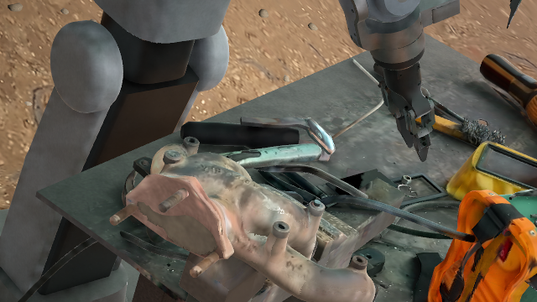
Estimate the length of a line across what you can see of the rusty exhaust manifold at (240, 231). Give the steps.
Actual size ≈ 27.1 cm
Endpoints: (141, 181), (375, 299)
Size in the image = √((375 − 141)² + (299 − 181)²) = 262 px
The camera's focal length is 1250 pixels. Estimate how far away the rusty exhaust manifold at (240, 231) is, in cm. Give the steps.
Depth = focal length × actual size ÷ size in the image = 1250 × 27.1 ÷ 262 = 129.3 cm
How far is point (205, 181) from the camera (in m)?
1.275
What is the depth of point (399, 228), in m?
1.798
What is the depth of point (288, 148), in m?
1.503
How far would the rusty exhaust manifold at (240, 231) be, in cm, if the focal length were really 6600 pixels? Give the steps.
Depth = focal length × actual size ÷ size in the image = 6600 × 27.1 ÷ 262 = 682.7 cm
